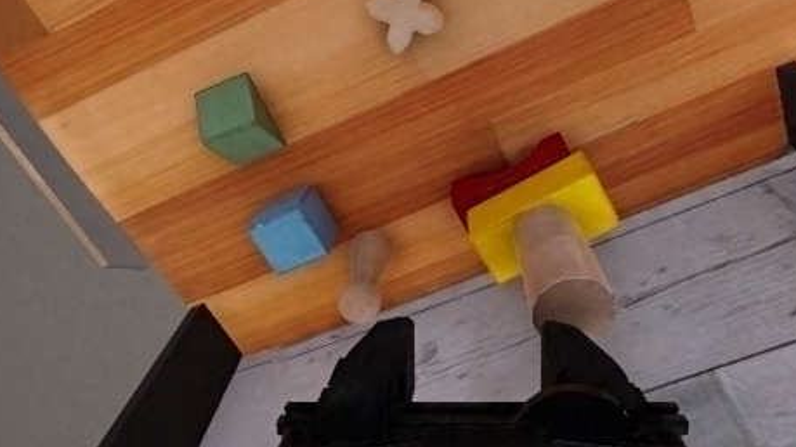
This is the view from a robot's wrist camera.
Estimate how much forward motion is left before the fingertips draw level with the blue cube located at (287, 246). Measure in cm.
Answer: 10.6 cm
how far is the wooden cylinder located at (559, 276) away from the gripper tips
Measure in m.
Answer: 0.038 m
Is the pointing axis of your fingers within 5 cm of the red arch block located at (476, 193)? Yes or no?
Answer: yes
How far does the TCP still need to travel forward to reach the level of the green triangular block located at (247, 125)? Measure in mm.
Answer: 101 mm
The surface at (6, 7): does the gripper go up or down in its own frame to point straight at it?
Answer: up
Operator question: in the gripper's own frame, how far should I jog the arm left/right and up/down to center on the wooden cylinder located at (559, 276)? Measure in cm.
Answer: right: 2.8 cm and up: 2.1 cm
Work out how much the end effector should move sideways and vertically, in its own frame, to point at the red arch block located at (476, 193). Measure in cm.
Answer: right: 0.2 cm and up: 3.5 cm
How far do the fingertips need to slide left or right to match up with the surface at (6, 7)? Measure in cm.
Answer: left: 21.1 cm
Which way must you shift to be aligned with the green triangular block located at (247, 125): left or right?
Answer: left
